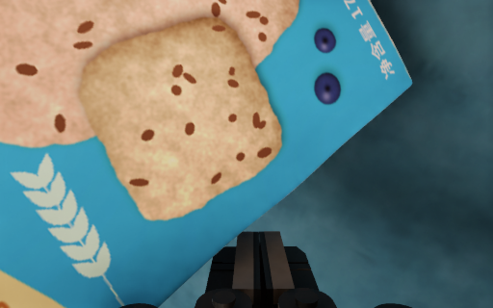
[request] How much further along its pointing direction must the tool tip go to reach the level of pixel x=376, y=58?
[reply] 0.8 inches
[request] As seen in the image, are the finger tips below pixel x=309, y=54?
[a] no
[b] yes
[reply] [b] yes
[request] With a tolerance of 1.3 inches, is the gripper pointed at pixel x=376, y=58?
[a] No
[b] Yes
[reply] [a] No
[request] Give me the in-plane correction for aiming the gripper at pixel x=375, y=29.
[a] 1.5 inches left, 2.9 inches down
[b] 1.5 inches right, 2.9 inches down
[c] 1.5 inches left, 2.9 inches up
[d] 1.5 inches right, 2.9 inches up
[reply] [d] 1.5 inches right, 2.9 inches up
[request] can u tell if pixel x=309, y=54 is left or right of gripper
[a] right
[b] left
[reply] [a] right
